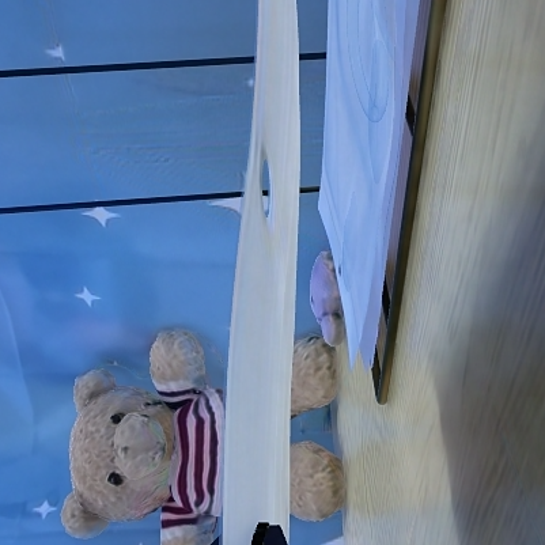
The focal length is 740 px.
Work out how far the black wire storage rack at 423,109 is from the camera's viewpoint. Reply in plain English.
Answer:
About 30.7 centimetres from the camera.
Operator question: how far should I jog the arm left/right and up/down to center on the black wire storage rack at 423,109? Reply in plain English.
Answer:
It needs 4.4 centimetres right and 4.5 centimetres up.
